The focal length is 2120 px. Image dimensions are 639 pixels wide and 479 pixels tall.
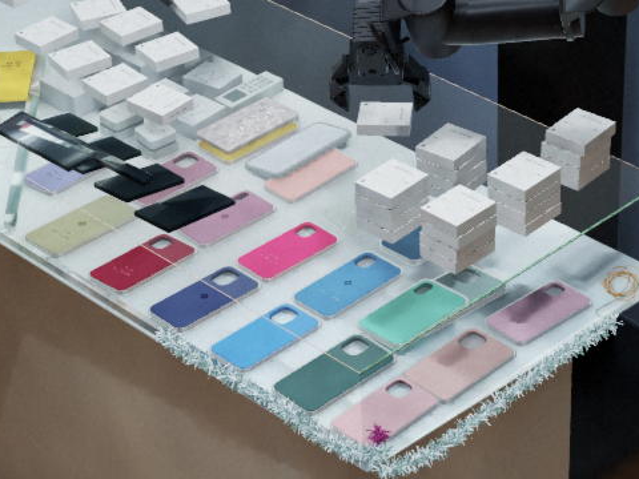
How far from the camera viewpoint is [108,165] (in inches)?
122.01

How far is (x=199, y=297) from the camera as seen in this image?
314.9 centimetres

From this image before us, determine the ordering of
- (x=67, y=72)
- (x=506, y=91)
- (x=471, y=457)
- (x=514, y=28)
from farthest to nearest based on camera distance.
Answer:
(x=506, y=91)
(x=67, y=72)
(x=471, y=457)
(x=514, y=28)

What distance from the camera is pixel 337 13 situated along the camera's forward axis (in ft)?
14.648

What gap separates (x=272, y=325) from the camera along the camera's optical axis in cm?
308.3

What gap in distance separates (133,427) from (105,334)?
168mm

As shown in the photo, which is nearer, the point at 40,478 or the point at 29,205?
the point at 29,205

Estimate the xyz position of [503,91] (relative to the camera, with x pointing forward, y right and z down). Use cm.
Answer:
(365.6, 31.8, -25.6)

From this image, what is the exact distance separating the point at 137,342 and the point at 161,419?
0.135 m

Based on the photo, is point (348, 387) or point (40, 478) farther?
point (40, 478)

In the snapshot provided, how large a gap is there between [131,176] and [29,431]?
2.872 ft

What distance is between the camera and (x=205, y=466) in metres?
3.284

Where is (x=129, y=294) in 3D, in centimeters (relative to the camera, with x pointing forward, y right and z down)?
(318.2, -28.4, 8.3)

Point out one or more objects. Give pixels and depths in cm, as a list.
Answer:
- white cable box [386, 117]: 321.5 cm

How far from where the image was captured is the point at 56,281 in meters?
3.446

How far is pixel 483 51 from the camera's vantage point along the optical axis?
13.727 feet

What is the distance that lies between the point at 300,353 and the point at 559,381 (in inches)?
16.34

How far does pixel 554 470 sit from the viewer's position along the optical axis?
327.3 centimetres
